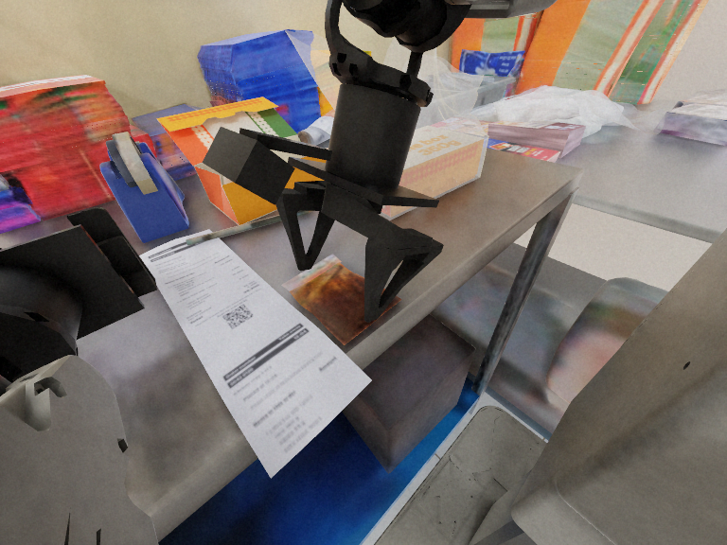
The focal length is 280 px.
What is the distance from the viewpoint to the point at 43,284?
154 millimetres

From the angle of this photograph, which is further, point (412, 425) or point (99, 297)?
point (412, 425)

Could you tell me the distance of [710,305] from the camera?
13.3 cm

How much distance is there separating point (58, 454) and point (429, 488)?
74.1cm

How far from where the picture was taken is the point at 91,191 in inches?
17.11

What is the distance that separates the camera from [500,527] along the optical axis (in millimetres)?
376

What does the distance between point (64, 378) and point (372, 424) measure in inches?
24.57

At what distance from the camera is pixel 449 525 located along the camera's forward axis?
0.577 m

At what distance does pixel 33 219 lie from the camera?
0.411 metres

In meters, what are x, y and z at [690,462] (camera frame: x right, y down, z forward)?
(0.125, 0.073, 0.109)

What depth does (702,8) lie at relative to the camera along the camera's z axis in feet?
2.329

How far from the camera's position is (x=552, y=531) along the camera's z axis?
22.4 cm

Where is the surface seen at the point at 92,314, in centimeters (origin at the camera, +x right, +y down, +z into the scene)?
(-17.9, 2.8, 18.7)

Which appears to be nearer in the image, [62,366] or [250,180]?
[62,366]

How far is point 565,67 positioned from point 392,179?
973 millimetres

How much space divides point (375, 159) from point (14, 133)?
496mm

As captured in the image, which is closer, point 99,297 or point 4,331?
point 4,331
